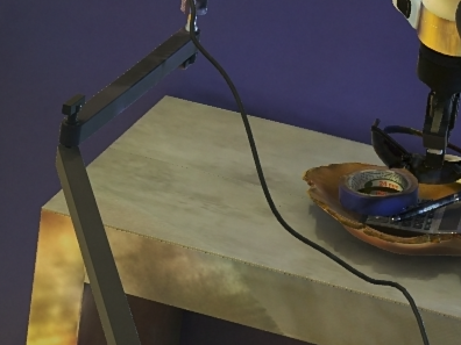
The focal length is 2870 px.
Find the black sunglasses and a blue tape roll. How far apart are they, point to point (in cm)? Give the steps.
Black sunglasses: at (398, 155), depth ≈ 341.0 cm
Blue tape roll: at (348, 181), depth ≈ 351.8 cm
Offset across the image ≈ 6.7 cm
Depth offset = 351.8 − 341.0 = 10.8 cm
Distance = √(offset across the image² + depth offset²) = √(6.7² + 10.8²) = 12.7 cm
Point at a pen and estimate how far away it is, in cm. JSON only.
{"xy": [432, 206], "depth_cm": 350.1}
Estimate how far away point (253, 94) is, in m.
3.791
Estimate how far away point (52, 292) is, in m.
3.470
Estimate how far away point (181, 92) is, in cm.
381.5
